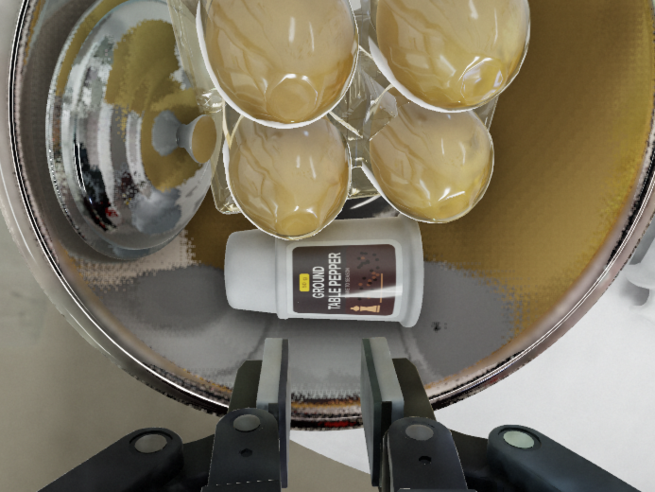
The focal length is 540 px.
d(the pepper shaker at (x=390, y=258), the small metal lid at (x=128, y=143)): 9.3 centimetres
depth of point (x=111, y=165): 15.0 centimetres
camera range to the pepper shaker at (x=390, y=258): 18.8 centimetres
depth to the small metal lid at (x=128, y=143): 15.3 centimetres
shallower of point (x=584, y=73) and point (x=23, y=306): point (x=584, y=73)
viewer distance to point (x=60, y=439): 117.5 centimetres
